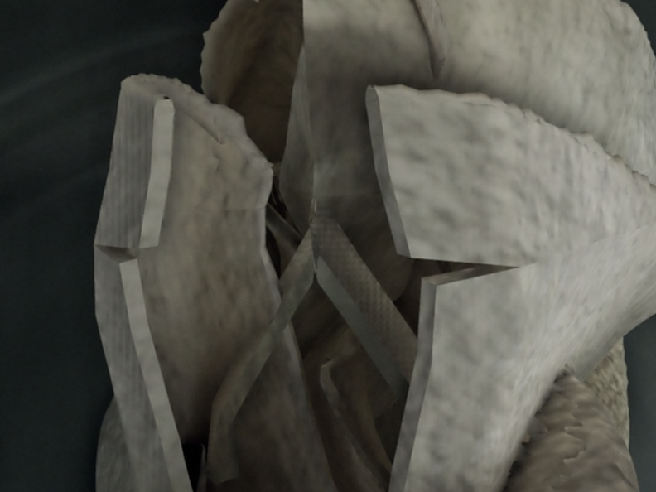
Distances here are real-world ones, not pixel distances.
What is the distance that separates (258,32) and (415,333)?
0.044 m

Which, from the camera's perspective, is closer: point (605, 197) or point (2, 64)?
point (605, 197)

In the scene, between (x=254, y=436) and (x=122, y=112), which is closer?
(x=122, y=112)

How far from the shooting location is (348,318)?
0.315ft

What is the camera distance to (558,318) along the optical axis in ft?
0.302

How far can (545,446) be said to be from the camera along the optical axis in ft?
0.316

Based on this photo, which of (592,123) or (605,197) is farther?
(592,123)

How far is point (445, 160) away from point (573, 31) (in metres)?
0.038

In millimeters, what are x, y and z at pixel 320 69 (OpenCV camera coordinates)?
(-1, -16, 92)

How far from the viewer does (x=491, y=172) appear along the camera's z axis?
8.0 cm

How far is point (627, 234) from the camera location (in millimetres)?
100

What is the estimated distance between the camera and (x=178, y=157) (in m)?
0.100

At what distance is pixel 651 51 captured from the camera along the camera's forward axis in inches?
5.14

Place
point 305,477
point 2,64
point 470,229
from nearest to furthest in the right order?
point 470,229
point 305,477
point 2,64

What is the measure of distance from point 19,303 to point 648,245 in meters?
0.108

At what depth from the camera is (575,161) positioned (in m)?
0.088

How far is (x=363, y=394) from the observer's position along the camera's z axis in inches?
3.93

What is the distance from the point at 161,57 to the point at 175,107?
63 millimetres

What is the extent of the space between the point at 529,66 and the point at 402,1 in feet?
0.062

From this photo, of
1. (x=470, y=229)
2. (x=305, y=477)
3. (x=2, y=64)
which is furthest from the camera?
(x=2, y=64)

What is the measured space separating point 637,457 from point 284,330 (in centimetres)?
9.7

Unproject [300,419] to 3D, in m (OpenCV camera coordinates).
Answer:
(-0.003, 0.018, 0.103)

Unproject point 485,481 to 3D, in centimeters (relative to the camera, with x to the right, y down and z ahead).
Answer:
(1.4, 2.1, 8.8)
